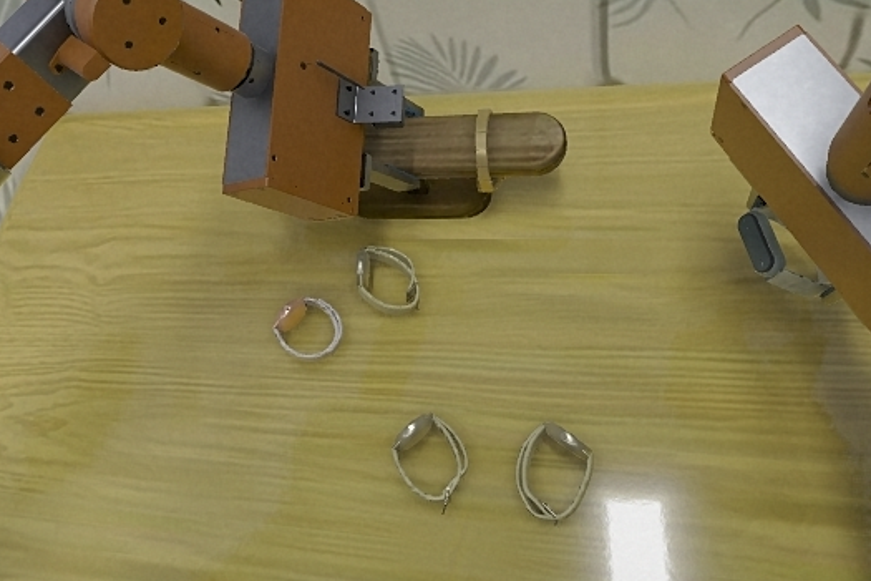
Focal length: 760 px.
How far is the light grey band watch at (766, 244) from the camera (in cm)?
49.2
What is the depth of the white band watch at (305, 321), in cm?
61.3
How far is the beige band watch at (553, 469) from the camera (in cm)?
50.7
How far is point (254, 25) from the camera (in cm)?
50.7
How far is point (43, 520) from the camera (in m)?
0.59
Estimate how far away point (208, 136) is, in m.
0.78
